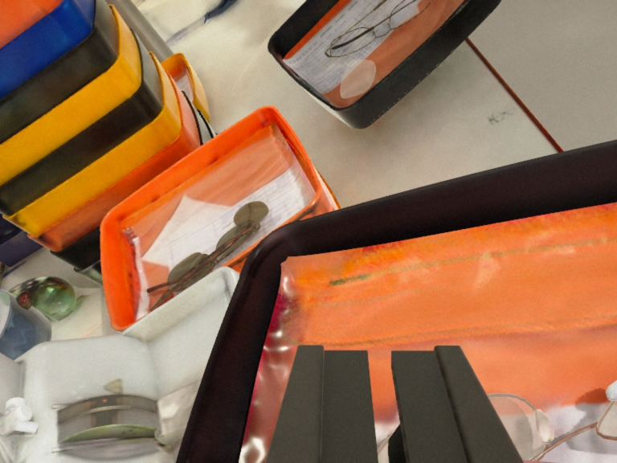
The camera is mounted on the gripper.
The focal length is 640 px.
**How far away from the viewer does the black tray at x=388, y=88 sit? A rough figure will do. Write numbers in words.**
sixty-four centimetres

**The translucent lens at x=357, y=73: more than 40 centimetres from the lens or not? Return a boolean.**
true

**Between the black tray at x=388, y=88 and the spot at pixel x=66, y=211, what's the distance? A rough figure will do. Write numbers in words.**
thirty-eight centimetres

**Distance of the spot at pixel x=66, y=211 from the lens? A rough figure will do. Write numbers in words.**
seventy-two centimetres

